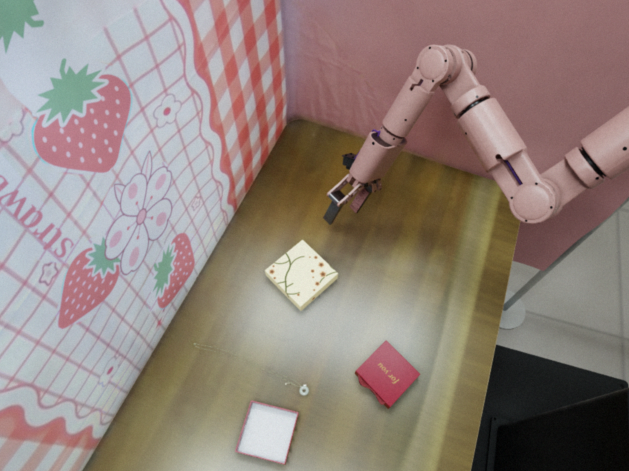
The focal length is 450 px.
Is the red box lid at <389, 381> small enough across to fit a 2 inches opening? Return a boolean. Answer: false
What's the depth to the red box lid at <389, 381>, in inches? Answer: 31.3 inches
